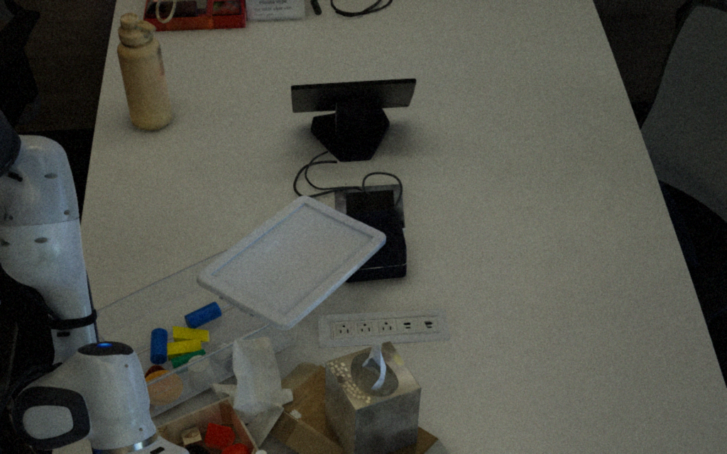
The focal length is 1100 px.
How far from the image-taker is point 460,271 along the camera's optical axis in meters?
2.104

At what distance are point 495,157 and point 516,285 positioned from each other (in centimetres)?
37.6

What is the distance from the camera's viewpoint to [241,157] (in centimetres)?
236.5

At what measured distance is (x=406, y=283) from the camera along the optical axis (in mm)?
2084

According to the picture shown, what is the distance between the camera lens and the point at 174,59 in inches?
103.84

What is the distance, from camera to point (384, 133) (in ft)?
7.876

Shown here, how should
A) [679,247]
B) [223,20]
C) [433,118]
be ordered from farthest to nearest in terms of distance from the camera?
1. [223,20]
2. [433,118]
3. [679,247]

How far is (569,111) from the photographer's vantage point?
8.074 ft

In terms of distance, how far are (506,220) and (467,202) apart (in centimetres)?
9.3

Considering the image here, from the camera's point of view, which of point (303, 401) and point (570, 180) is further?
point (570, 180)

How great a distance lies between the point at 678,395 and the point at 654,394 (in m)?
0.039

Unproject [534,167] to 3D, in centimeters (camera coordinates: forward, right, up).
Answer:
(232.4, 35.9, 12.6)

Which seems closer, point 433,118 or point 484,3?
point 433,118

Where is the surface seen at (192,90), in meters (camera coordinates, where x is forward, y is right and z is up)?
(2.544, -0.393, 0.315)

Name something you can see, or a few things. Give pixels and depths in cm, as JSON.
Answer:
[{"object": "beige water bottle", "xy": [153, 95], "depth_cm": 237.7}, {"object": "white bin lid", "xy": [308, 271], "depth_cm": 195.6}, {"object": "white crumpled paper", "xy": [258, 398], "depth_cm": 179.4}, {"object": "blue cylinder", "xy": [194, 317], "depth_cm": 198.6}]

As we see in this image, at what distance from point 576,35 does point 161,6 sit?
3.336 ft

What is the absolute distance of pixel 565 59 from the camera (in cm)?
260.9

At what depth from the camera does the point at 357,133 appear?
2.374 metres
